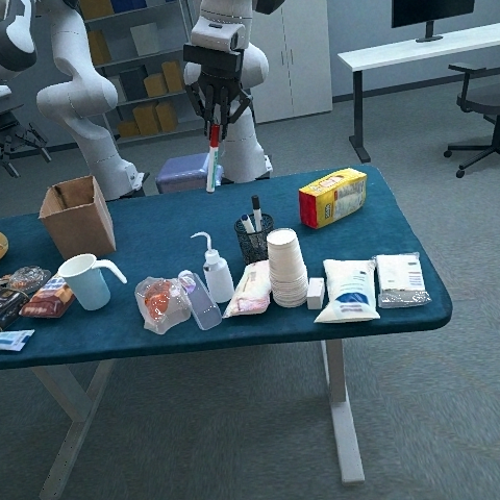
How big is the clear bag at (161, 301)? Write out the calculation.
Real size ≈ 9.7 cm
Opposite edges: (141, 313), (184, 289)
Apparent size = √((184 − 141)² + (313 − 289)²) = 49 px
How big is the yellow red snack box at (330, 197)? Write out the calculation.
Real size ≈ 18.5 cm
Opposite edges: (300, 212), (365, 181)
Apparent size = √((365 − 300)² + (212 − 181)²) = 72 px
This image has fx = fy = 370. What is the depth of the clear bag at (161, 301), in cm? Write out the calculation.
Depth = focal length × real size / apparent size = 370 × 9.7 / 49 = 73.2 cm
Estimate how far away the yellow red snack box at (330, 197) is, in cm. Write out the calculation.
Depth = focal length × real size / apparent size = 370 × 18.5 / 72 = 95.1 cm
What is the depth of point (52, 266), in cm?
102.3
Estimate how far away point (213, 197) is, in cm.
120.7
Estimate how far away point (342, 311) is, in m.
0.651
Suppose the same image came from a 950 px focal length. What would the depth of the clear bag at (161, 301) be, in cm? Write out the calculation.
Depth = focal length × real size / apparent size = 950 × 9.7 / 49 = 188.1 cm
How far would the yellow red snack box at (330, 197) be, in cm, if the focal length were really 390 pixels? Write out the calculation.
Depth = focal length × real size / apparent size = 390 × 18.5 / 72 = 100.2 cm
